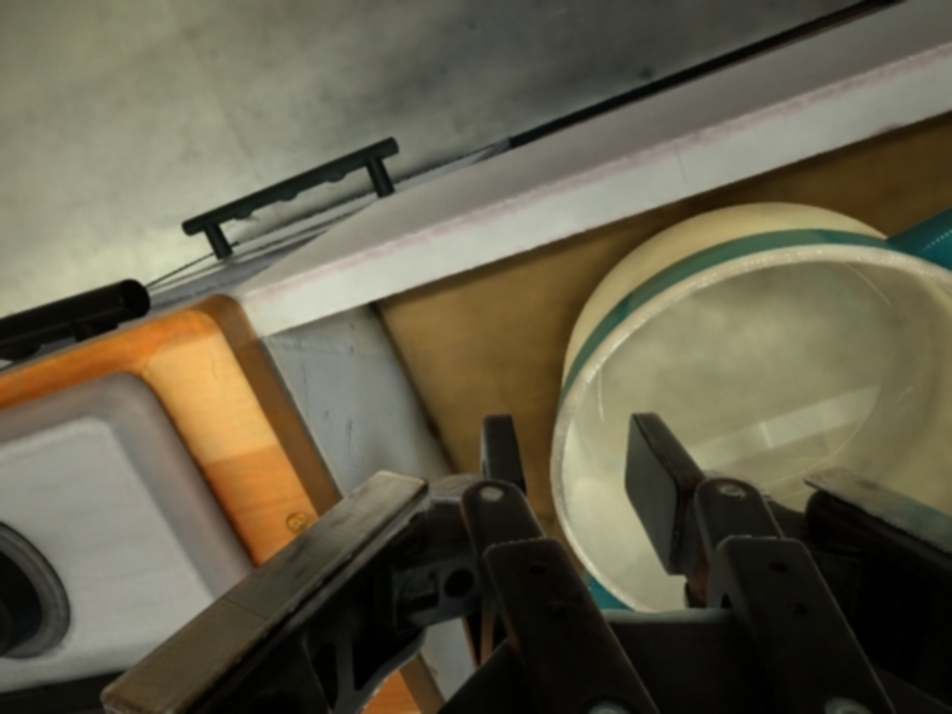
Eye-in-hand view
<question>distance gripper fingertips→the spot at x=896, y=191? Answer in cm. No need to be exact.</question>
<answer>13 cm</answer>
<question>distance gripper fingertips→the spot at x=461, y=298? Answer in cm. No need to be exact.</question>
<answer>8 cm</answer>
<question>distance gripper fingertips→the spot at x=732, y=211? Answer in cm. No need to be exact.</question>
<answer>8 cm</answer>
